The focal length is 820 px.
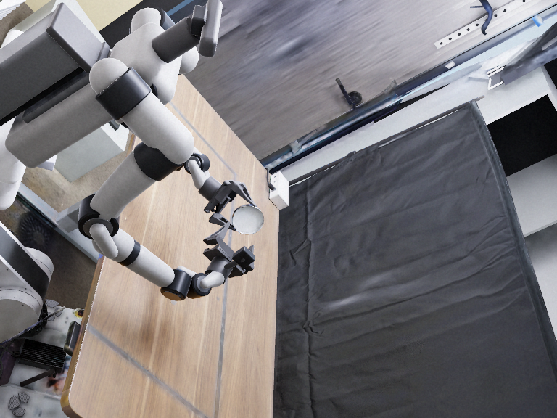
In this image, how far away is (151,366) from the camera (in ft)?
6.656

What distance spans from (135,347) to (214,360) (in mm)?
332

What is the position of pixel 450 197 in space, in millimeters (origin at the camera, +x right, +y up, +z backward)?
(590, 39, -2824)

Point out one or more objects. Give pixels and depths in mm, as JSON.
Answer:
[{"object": "white box", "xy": [281, 189], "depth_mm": 3100}, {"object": "round white lid", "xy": [244, 218], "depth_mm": 2177}]

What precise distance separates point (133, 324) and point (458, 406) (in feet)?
3.056

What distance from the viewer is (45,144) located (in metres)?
1.797

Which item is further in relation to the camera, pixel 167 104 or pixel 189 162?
pixel 167 104

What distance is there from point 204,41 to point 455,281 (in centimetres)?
131.3

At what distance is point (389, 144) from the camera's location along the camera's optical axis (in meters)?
3.108

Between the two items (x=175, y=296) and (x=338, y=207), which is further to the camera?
(x=338, y=207)

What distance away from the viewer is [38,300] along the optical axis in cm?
255.5

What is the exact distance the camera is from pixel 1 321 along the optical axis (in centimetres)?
255.3

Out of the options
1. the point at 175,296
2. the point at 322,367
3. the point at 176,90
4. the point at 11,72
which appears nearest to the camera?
the point at 11,72

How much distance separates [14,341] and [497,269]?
5.452ft

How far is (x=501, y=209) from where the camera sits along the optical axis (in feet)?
8.593

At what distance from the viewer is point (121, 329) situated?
199.1 centimetres

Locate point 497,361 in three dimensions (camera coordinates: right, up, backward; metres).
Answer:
(0.614, -0.425, -2.298)

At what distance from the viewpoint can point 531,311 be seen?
2.332 m
